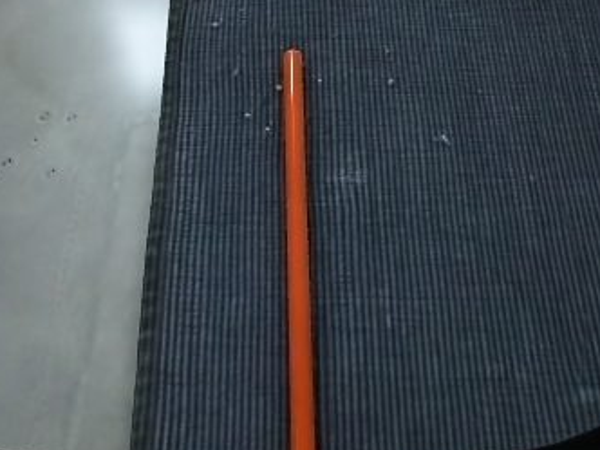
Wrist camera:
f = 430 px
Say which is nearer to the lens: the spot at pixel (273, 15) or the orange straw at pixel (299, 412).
orange straw at pixel (299, 412)

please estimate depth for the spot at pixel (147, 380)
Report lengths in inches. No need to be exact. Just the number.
6

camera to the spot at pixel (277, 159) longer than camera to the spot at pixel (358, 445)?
Yes

